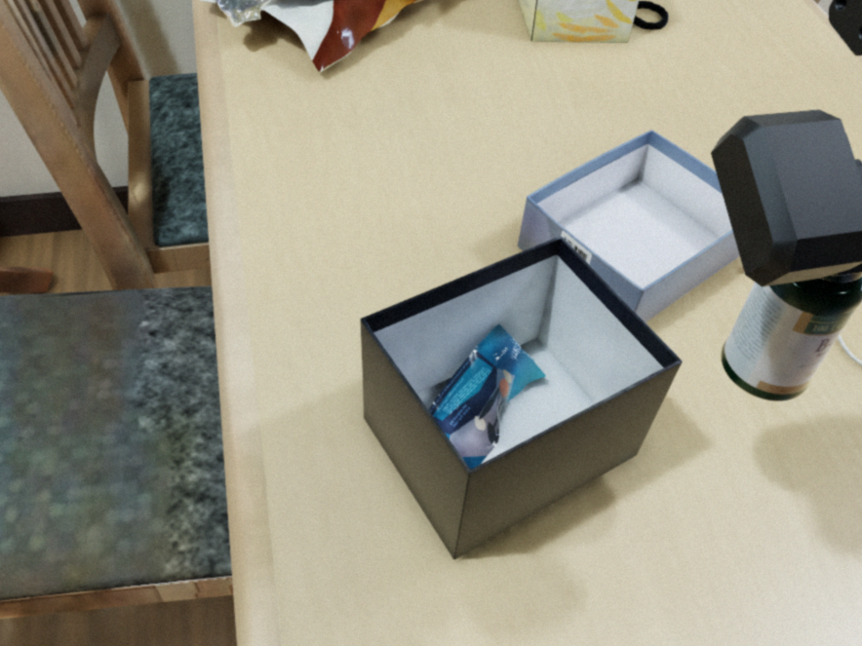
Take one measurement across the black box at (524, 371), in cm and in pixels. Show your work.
Physical span ≈ 18.2 cm
Opposite edges: (385, 452), (632, 309)
Apparent span = √((632 - 385)² + (452 - 309)²) = 285 px
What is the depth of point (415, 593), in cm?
48.1
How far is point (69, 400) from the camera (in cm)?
86.5
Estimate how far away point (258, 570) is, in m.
0.481
